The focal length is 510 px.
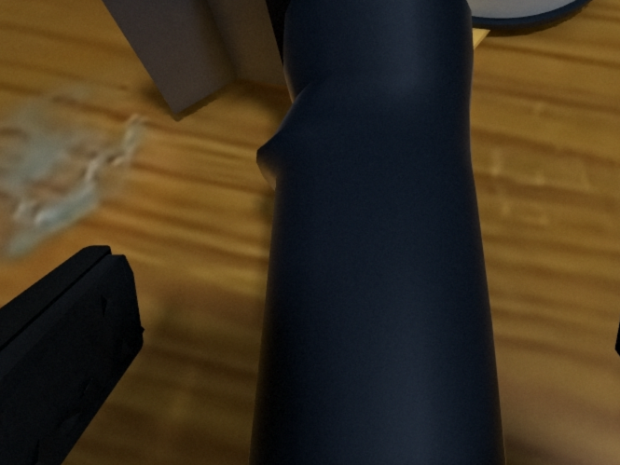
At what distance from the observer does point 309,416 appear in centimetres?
7.9

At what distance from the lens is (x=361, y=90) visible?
96mm

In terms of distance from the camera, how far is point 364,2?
3.66 inches

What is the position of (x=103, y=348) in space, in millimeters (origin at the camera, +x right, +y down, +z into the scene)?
(-24, 14, 65)

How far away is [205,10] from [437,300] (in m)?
0.10

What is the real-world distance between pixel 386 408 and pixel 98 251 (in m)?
0.05

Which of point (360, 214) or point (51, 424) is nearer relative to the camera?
point (51, 424)

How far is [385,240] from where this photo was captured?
0.281 ft

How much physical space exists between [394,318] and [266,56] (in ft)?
0.31

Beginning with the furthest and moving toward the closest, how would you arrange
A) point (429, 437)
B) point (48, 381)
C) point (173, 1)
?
point (173, 1) → point (429, 437) → point (48, 381)

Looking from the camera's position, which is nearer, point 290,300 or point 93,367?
point 93,367

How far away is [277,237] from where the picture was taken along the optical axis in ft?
0.31

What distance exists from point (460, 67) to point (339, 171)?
3.4 centimetres

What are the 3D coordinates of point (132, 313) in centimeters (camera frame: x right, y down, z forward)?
(-2.3, 1.1, 7.2)

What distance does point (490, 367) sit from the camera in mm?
83

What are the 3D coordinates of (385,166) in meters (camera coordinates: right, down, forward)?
(0.014, -0.012, 0.091)

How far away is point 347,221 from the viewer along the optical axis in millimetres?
88

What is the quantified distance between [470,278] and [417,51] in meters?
0.04

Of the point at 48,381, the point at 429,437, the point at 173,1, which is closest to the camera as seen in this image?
the point at 48,381

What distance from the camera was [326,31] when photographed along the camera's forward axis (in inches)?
3.81

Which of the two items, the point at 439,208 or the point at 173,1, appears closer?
the point at 439,208

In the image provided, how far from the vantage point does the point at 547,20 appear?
152 millimetres

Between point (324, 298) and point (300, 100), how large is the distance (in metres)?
0.04
